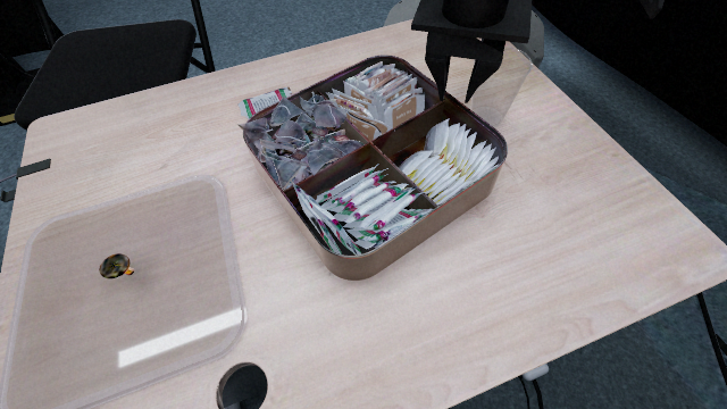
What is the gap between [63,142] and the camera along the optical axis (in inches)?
21.71

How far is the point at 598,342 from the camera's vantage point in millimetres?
935

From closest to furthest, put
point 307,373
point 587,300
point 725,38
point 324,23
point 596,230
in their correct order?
point 307,373 < point 587,300 < point 596,230 < point 725,38 < point 324,23

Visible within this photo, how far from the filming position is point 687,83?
1297 mm

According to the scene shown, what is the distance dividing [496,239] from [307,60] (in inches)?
17.35

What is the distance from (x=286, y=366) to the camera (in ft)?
1.19

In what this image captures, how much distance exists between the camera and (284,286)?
409 mm

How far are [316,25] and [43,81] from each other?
1.19 meters

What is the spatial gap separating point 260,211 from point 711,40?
1566 millimetres

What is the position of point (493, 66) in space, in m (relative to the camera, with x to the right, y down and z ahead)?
(0.121, -0.129, 0.338)

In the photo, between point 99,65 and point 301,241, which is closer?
point 301,241

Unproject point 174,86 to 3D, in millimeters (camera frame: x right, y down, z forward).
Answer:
(-320, -199, 612)

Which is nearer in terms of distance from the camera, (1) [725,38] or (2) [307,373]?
(2) [307,373]

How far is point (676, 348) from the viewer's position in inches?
36.18

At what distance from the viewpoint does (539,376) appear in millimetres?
870

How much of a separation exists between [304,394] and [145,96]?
0.54 metres

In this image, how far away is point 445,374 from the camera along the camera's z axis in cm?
35.3
